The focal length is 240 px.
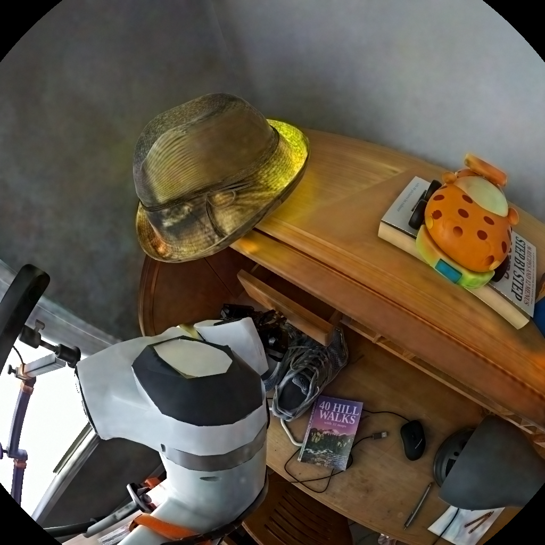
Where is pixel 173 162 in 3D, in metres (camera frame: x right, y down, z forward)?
(-0.104, -0.116, 0.216)

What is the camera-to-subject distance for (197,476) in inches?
4.63

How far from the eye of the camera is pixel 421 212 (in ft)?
0.551

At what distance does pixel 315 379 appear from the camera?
448 mm

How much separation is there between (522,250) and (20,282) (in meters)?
0.553

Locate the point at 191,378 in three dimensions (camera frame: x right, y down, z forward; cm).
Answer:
(-4.9, 6.5, 12.9)

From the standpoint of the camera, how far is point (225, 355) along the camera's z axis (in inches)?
6.63

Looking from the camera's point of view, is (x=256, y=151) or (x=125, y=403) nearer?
(x=125, y=403)

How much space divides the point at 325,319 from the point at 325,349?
0.102 metres

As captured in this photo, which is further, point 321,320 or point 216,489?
point 321,320

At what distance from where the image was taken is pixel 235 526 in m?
0.116

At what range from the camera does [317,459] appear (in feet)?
1.330

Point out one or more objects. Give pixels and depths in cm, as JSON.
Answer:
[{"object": "orange toy", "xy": [453, 234], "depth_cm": 13.1}, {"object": "hat", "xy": [220, 139], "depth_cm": 21.7}, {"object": "black computer mouse", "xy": [413, 439], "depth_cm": 37.3}, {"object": "dark grey desk lamp", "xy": [468, 451], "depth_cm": 13.6}, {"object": "purple paperback book", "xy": [325, 420], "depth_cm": 45.5}, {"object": "grey sneaker", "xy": [315, 374], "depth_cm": 44.9}]

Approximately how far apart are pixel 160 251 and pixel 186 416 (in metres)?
0.272

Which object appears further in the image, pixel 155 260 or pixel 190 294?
pixel 190 294

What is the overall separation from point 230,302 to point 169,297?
0.219 metres

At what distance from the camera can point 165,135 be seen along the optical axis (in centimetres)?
19.8

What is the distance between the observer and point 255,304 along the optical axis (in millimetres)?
661
